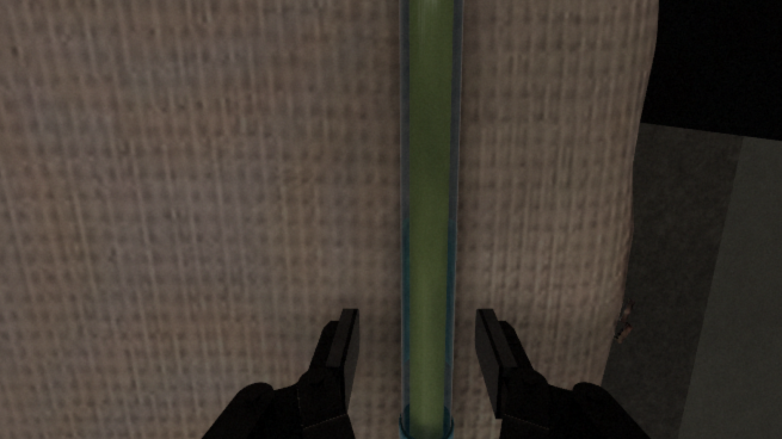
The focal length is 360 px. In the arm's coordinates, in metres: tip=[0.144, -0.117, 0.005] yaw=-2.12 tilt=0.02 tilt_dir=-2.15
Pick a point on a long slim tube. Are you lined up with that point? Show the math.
Long slim tube: pixel (431, 106)
Going straight down, the gripper lands at: (416, 315)
Offset right in the picture ~ 0.005 m
Offset up in the picture ~ 0.098 m
Picture right, in the arm's axes = (cos(yaw), sin(yaw)) = (cos(-2.12), sin(-2.12)) = (-0.522, -0.853)
Picture up, in the arm's axes = (-sin(yaw), cos(yaw)) = (0.853, -0.522)
Move = offset right * picture right + offset up * picture up = 0.005 * (-0.522, -0.853) + 0.098 * (0.853, -0.522) = (0.081, -0.055) m
New position = tip + move = (0.144, -0.117) + (0.081, -0.055) = (0.225, -0.172) m
Length of the move = sqrt(0.081**2 + (-0.055)**2) = 0.098 m
Lined up (within 0.02 m)? 0.098 >= 0.02, so no
